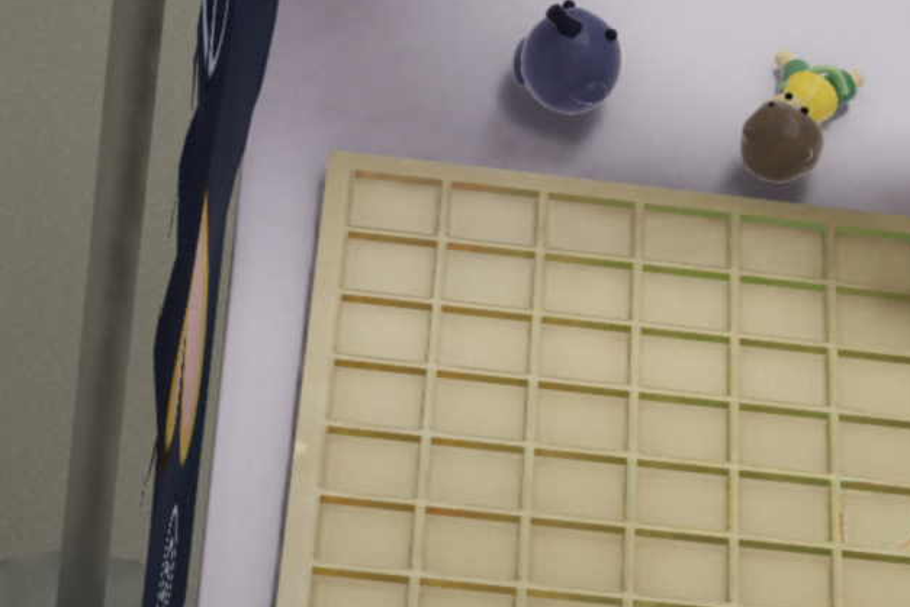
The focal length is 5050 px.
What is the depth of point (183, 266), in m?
1.299
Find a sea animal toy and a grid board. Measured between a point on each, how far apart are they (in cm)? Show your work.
Sea animal toy: pixel (553, 60), depth ≈ 153.4 cm
Grid board: pixel (655, 481), depth ≈ 142.3 cm
Offset across the image ≈ 12.3 cm
Depth offset = 153.4 - 142.3 = 11.1 cm
Straight-line distance = sqrt(offset across the image^2 + depth offset^2) = sqrt(12.3^2 + 11.1^2) = 16.6 cm
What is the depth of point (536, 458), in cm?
142.2
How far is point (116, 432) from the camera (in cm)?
225.7
